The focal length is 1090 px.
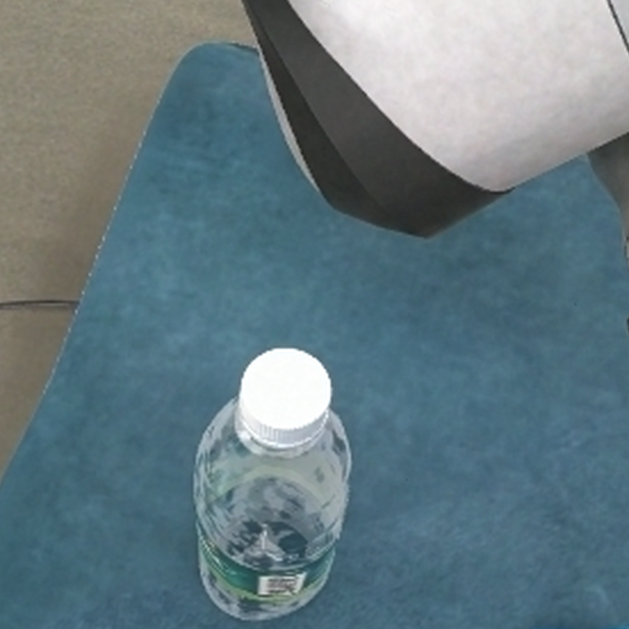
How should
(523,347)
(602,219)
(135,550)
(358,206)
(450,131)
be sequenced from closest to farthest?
(450,131) → (358,206) → (135,550) → (523,347) → (602,219)

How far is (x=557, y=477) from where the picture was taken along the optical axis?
59.8cm

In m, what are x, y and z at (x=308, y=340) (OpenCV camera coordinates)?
(-0.003, 0.015, 0.626)

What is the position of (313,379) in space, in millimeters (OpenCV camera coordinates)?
(0, 22, 367)

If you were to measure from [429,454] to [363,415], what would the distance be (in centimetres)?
4.3

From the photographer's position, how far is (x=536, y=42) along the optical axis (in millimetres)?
318

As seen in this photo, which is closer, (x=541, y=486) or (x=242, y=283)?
(x=541, y=486)

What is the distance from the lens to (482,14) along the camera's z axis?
32.0 cm

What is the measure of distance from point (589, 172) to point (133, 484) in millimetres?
351

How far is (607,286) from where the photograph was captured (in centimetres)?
66.1

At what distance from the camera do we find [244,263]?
646 millimetres

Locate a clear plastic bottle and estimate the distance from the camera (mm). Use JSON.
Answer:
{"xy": [251, 520], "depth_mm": 399}

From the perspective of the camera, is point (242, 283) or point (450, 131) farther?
point (242, 283)

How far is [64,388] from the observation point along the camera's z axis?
59.9cm

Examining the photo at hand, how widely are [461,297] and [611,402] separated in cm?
10.8

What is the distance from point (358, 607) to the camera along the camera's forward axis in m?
0.554

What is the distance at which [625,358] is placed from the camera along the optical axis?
2.093 ft

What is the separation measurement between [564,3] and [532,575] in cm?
34.7
